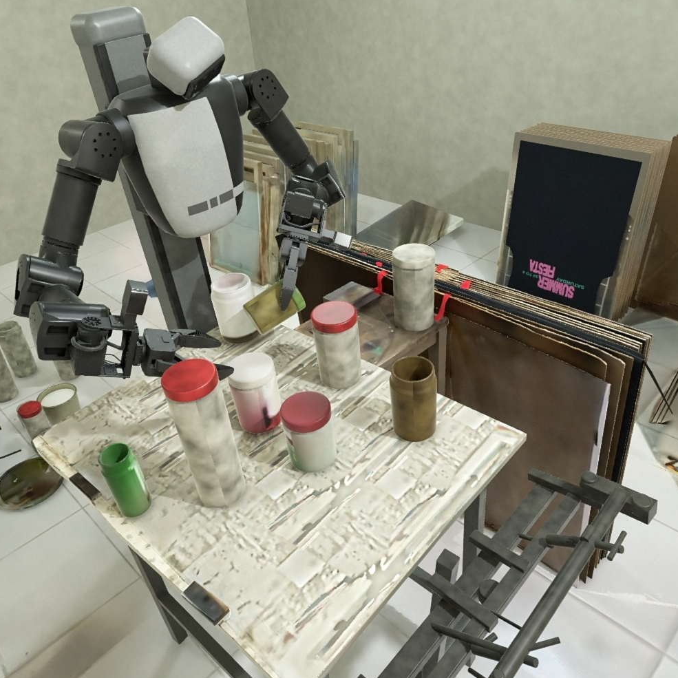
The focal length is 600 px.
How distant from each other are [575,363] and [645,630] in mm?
815

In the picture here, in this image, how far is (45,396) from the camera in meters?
2.517

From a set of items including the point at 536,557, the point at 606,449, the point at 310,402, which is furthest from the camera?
the point at 606,449

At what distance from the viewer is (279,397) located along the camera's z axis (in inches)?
47.13

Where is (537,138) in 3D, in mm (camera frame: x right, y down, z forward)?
(898, -908, 2694)

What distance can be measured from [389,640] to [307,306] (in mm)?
1045

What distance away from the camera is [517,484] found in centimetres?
169.9

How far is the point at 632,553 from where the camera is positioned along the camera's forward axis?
70.66 inches

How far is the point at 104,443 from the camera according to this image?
4.008 feet

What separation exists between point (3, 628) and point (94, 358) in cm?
123.3

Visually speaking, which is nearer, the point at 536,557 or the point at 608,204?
the point at 536,557

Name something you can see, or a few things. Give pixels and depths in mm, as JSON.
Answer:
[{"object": "green container", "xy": [130, 500], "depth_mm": 1030}, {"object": "white-lidded jar", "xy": [262, 396], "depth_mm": 1147}]

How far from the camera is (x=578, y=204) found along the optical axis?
2659 millimetres

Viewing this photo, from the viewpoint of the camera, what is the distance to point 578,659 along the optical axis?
154.8 cm

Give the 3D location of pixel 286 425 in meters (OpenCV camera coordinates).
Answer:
(-0.092, 0.151, 1.045)

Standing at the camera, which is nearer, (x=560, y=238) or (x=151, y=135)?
(x=151, y=135)

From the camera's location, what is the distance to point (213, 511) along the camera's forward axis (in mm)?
1051

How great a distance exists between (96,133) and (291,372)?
643 millimetres
